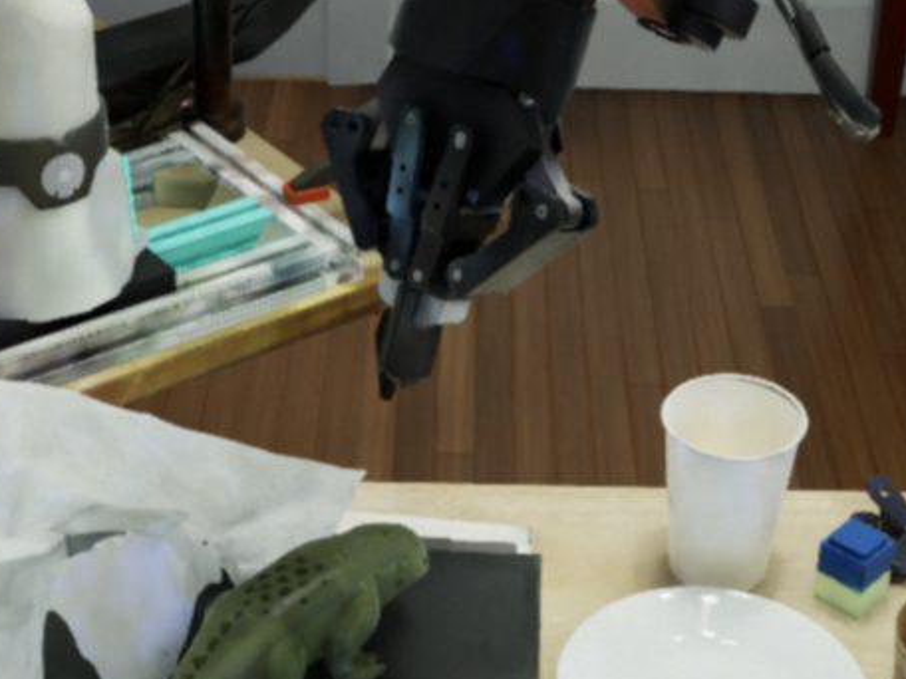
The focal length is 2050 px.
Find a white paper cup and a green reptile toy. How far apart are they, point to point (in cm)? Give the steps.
White paper cup: pixel (714, 523), depth ≈ 120.0 cm
Green reptile toy: pixel (249, 656), depth ≈ 80.1 cm
Offset in the image plane ≈ 23.4 cm
Depth offset = 120.0 - 80.1 = 39.9 cm
Straight-line distance = sqrt(offset in the image plane^2 + depth offset^2) = sqrt(23.4^2 + 39.9^2) = 46.3 cm
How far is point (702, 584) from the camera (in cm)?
123.0
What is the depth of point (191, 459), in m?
0.96
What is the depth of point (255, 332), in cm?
157.9
